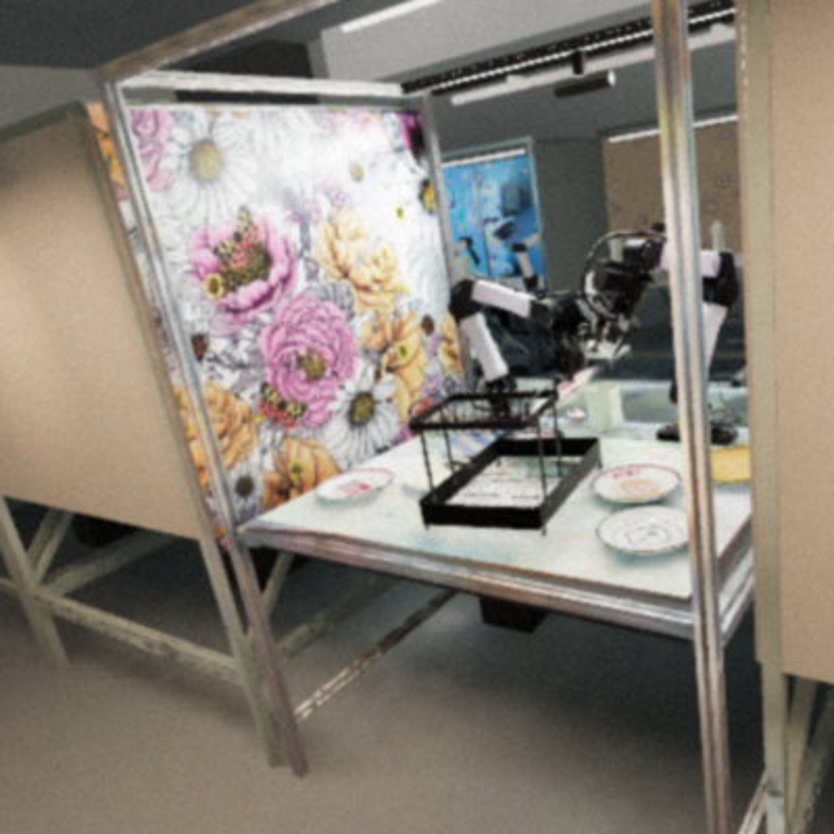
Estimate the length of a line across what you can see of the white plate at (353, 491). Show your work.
Real span: about 20.0 cm
Edge pixels: (315, 492), (393, 476)
Apparent span = sqrt((393 - 315)^2 + (492 - 476)^2) = 80 px
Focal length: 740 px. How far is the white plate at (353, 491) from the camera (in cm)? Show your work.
Distance from the camera = focal length * real span / apparent span = 740 * 20.0 / 80 = 185.0 cm
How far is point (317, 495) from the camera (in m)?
1.82
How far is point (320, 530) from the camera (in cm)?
167.7
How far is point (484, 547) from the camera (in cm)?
148.2
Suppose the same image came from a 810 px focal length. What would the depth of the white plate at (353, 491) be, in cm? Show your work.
Distance from the camera = focal length * real span / apparent span = 810 * 20.0 / 80 = 202.5 cm
